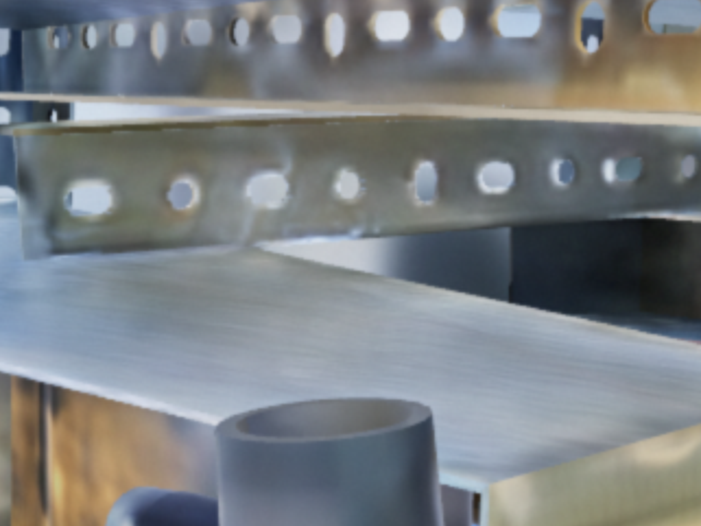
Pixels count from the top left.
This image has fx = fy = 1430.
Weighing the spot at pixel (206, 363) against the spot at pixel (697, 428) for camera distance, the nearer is the spot at pixel (697, 428).
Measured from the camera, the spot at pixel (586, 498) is 181 millimeters away.
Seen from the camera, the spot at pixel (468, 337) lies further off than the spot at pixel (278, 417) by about 115 millimeters.
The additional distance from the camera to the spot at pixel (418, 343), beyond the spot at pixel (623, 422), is 48 millimeters.
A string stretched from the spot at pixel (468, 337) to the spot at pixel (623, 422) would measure 56 millimeters.
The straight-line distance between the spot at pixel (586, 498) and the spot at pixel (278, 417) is 64 millimeters.
